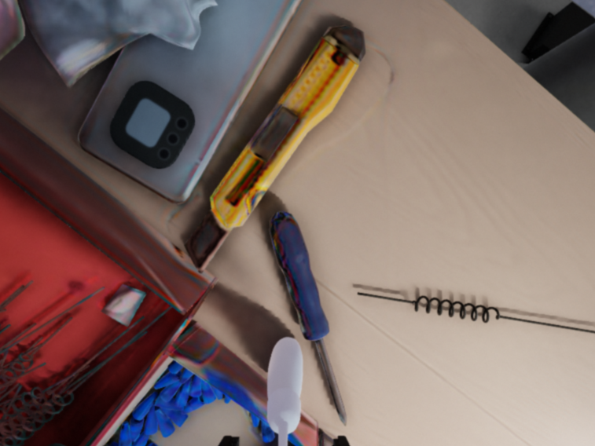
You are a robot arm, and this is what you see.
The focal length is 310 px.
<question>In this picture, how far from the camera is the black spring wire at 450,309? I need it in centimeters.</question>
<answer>20.9</answer>
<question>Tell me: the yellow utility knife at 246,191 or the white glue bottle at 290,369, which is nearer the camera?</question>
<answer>white glue bottle</answer>
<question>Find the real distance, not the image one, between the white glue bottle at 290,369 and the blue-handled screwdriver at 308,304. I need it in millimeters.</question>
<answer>40</answer>
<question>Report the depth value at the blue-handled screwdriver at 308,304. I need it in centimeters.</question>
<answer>19.1</answer>
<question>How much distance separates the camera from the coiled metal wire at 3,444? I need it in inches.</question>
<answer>7.1</answer>
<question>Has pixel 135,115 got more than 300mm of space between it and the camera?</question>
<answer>No</answer>
